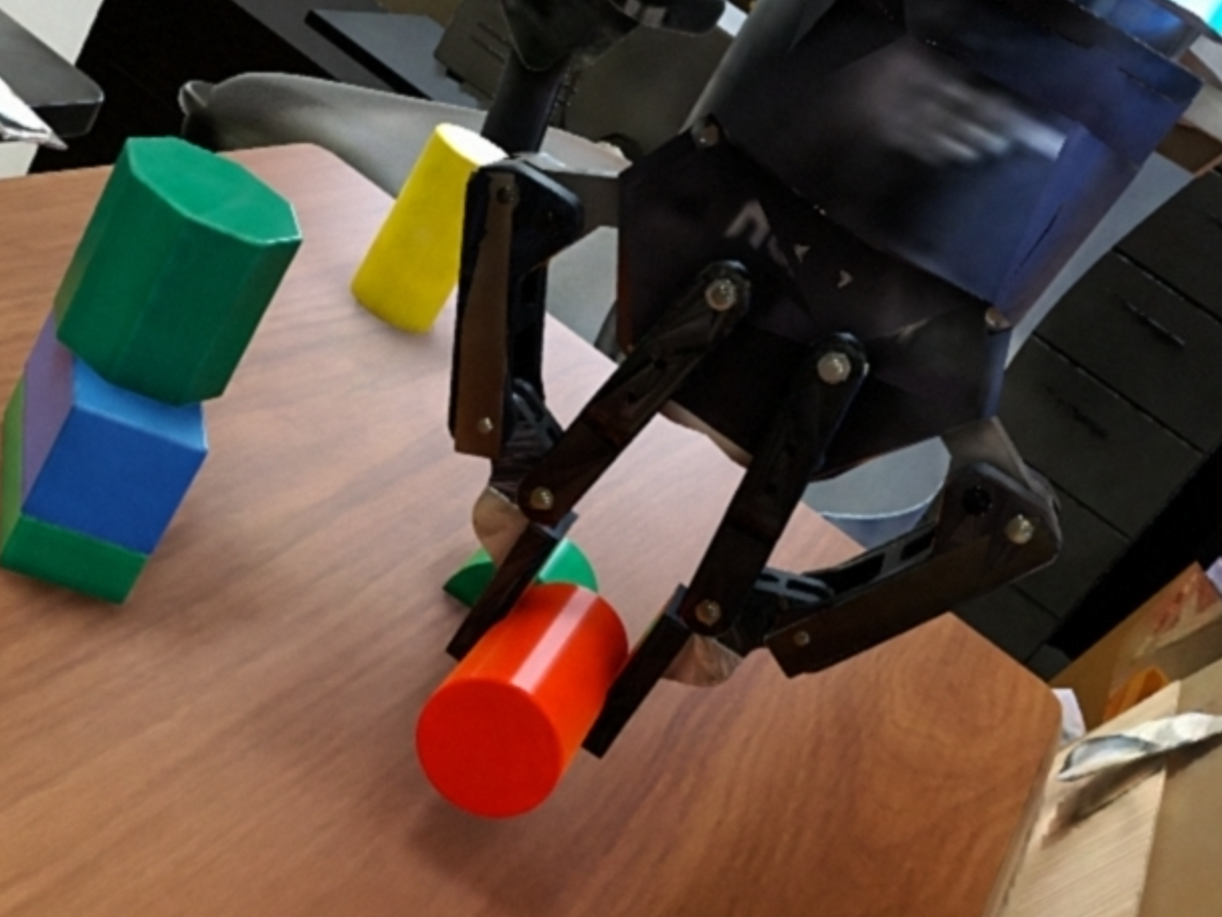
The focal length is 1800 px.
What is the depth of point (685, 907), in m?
0.398
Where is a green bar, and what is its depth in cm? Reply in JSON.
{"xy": [118, 568], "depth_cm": 37.6}
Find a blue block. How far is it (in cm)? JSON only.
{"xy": [75, 459], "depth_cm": 35.8}
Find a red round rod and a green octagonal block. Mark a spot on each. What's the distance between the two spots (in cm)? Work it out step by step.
Red round rod: at (487, 707), depth ≈ 34.7 cm
Green octagonal block: at (188, 310), depth ≈ 35.5 cm
Gap across the image ≈ 9.8 cm
Depth gap = 35.5 - 34.7 = 0.8 cm
Distance = √(gap across the image² + depth gap²) = √(9.8² + 0.8²) = 9.8 cm
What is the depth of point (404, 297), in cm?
57.0
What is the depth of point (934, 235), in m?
0.313
